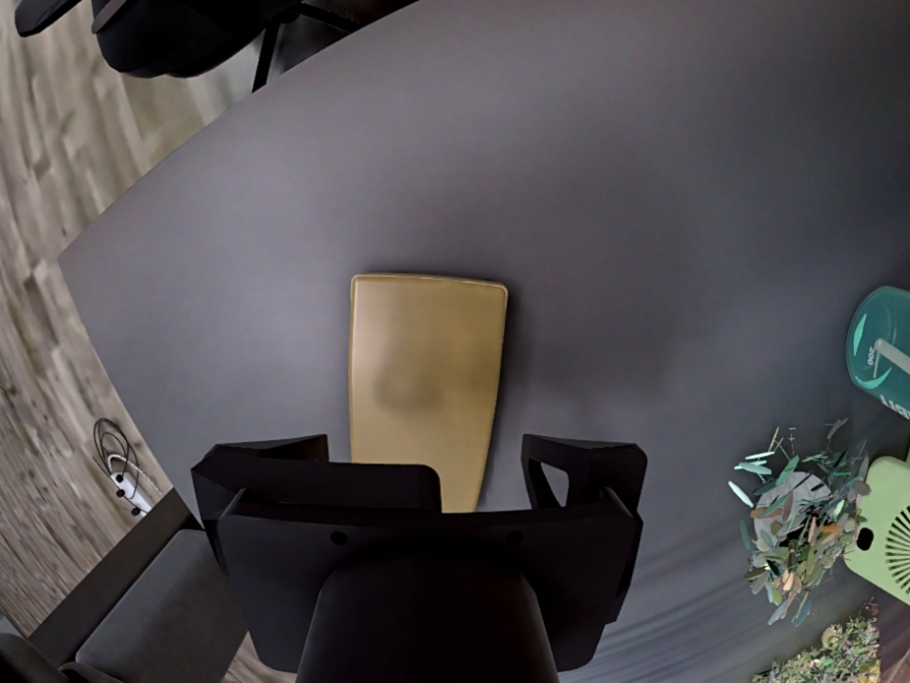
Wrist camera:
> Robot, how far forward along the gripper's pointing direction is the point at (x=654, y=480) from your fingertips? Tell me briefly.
4.2 centimetres.
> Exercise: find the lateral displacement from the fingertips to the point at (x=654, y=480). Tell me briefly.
14.9 centimetres right, more or less.
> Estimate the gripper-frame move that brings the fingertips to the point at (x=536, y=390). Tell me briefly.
It needs 6.3 centimetres right, 1.1 centimetres up and 4.7 centimetres forward.
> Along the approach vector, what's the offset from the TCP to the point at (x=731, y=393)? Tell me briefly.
I'd say 3.4 centimetres.
